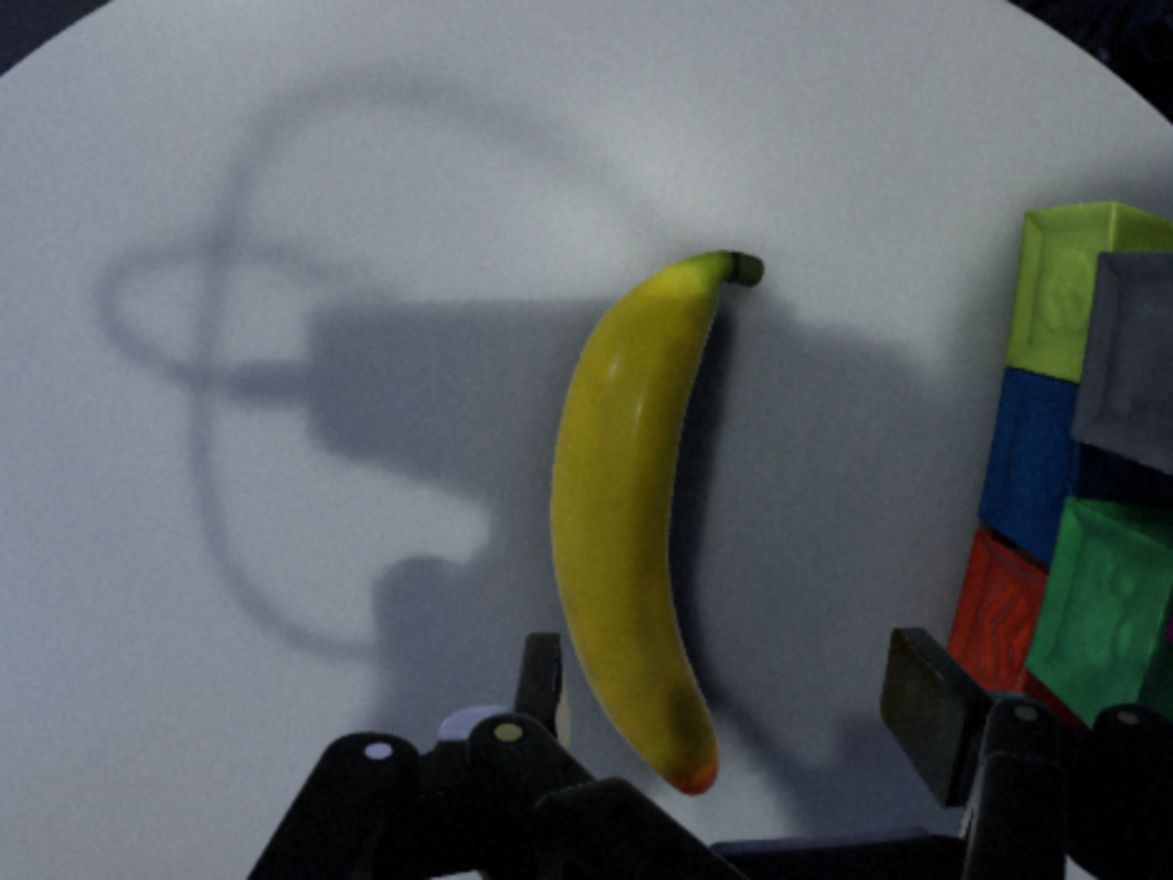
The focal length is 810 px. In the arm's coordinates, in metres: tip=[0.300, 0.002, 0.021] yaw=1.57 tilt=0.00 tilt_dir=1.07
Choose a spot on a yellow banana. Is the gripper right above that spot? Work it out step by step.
Yellow banana: pixel (616, 533)
Where the gripper would land: (668, 521)
Offset right in the image ~ -0.019 m
Offset up in the image ~ 0.008 m
Image right, in the arm's axes = (cos(yaw), sin(yaw)) = (cos(1.57), sin(1.57)) = (0.001, 1.000)
Image up, in the arm's axes = (-sin(yaw), cos(yaw)) = (-1.000, 0.001)
Move = offset right * image right + offset up * image up = -0.019 * (0.001, 1.000) + 0.008 * (-1.000, 0.001) = (-0.008, -0.019) m
Goal = tip + move = (0.300, 0.002) + (-0.008, -0.019) = (0.292, -0.017) m
Length of the move = sqrt((-0.008)**2 + (-0.019)**2) = 0.021 m
Lined up (within 0.02 m)? 0.021 >= 0.02, so no
